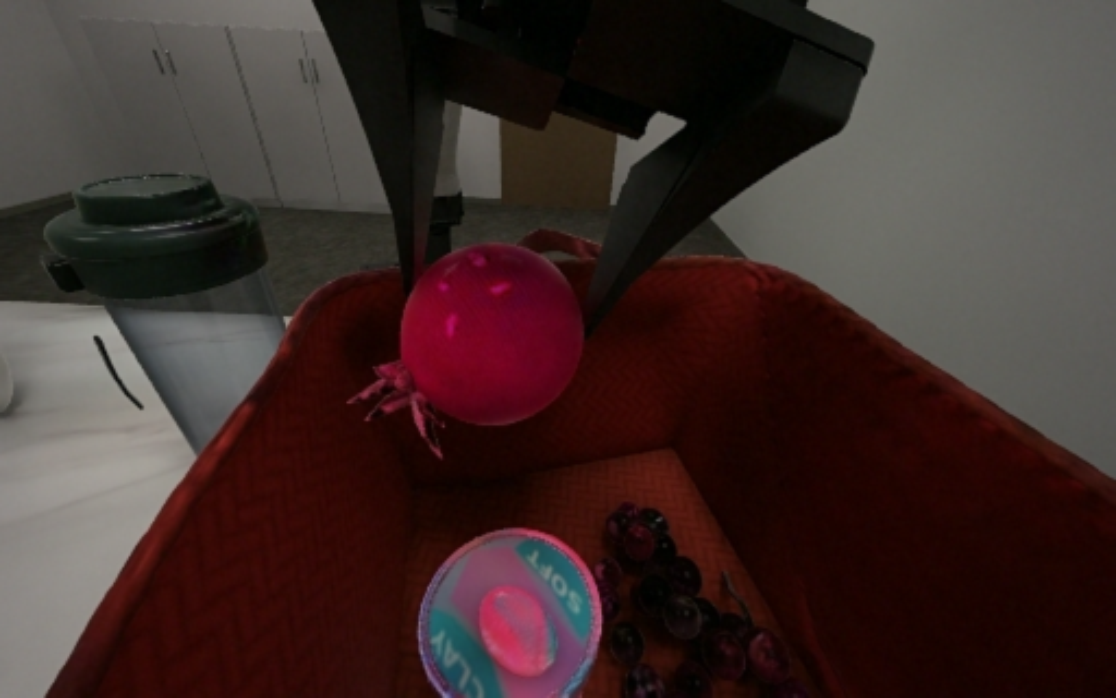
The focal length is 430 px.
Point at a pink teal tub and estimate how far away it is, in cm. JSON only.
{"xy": [504, 646], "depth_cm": 14.7}
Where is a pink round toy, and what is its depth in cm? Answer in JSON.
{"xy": [476, 319], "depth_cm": 14.3}
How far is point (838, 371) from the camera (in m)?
0.210
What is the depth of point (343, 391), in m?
0.210
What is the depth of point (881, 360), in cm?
19.1
